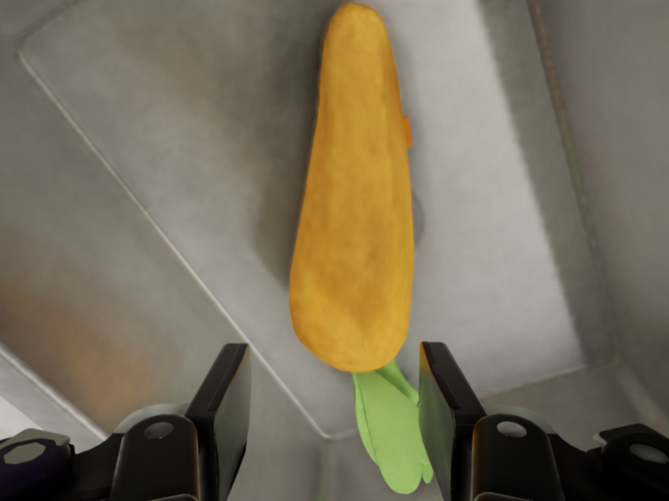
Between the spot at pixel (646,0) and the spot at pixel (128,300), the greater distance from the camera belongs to the spot at pixel (128,300).
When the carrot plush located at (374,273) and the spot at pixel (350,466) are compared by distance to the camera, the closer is the carrot plush located at (374,273).
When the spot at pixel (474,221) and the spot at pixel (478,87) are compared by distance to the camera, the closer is the spot at pixel (478,87).
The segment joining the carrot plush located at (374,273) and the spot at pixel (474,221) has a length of 5.1 centimeters.
